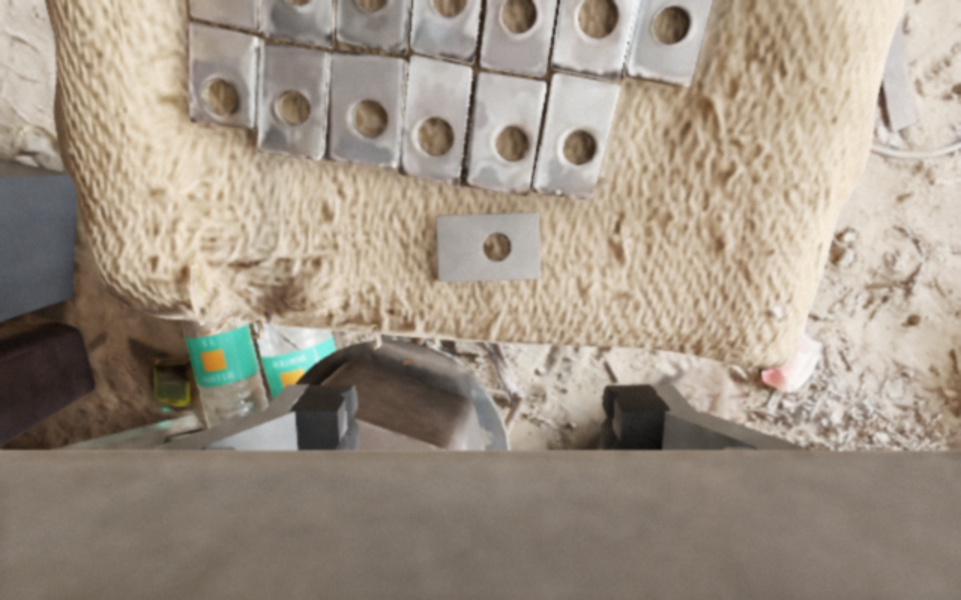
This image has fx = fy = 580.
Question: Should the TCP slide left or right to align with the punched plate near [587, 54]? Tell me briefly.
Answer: Right!

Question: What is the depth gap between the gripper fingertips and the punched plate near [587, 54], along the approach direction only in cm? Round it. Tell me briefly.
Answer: Roughly 9 centimeters ahead of the tips.

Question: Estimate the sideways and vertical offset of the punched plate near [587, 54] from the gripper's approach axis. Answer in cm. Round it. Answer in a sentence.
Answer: In the tool frame, pointing the fingers straight at the punched plate near [587, 54] calls for a shift of 4 centimeters right and 9 centimeters up.

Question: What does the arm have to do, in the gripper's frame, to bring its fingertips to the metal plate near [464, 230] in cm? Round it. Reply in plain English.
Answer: To get to the metal plate near [464, 230]: 1 centimeter left, 3 centimeters up and 9 centimeters forward.

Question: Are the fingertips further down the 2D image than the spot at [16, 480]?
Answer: No.

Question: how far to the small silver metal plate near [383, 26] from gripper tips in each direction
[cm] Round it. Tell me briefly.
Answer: Looks like 3 centimeters left, 10 centimeters up and 9 centimeters forward.

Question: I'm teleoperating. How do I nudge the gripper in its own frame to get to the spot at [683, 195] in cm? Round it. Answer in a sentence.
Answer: Move the gripper 7 centimeters right, 4 centimeters up and 9 centimeters forward.

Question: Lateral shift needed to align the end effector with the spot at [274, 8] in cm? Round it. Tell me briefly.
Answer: 7 centimeters left, more or less.

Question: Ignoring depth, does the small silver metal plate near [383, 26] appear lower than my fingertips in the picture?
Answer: No.

